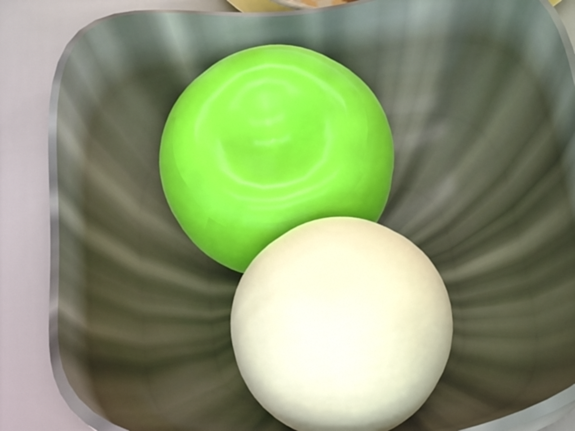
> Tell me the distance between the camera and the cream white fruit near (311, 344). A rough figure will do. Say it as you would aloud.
twenty inches
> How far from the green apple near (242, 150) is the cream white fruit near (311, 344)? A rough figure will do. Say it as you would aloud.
three inches
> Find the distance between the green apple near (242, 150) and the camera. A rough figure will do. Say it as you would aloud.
twenty-two inches
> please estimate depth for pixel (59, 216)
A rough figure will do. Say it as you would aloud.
twenty-two inches
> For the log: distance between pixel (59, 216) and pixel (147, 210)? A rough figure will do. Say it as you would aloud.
two inches
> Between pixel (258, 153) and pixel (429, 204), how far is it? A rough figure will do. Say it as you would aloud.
three inches
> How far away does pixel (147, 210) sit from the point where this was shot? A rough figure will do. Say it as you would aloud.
twenty-four inches
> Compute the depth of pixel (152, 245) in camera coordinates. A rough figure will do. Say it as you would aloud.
twenty-four inches
